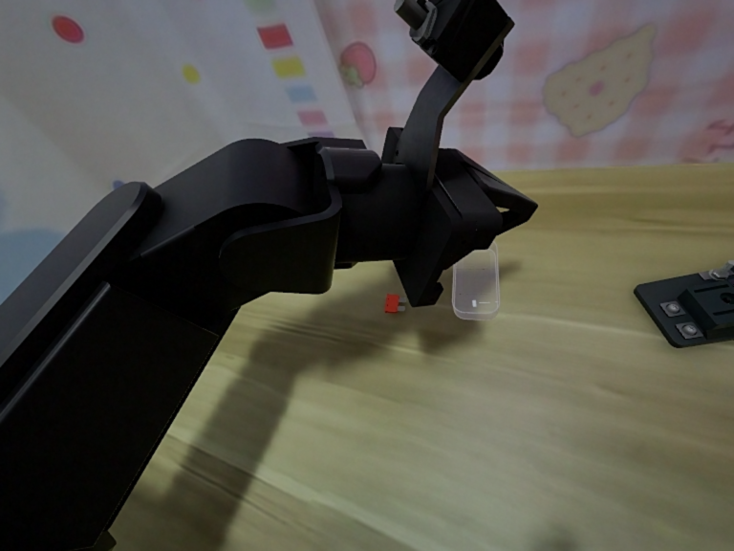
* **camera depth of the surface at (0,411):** 10.4 centimeters
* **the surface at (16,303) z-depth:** 12.4 centimeters
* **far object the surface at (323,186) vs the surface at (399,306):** The surface at (399,306)
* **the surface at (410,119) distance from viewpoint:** 15.7 centimeters
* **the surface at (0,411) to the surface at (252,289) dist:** 9.3 centimeters
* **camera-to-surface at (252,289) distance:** 15.1 centimeters
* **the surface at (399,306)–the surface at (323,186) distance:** 15.3 centimeters
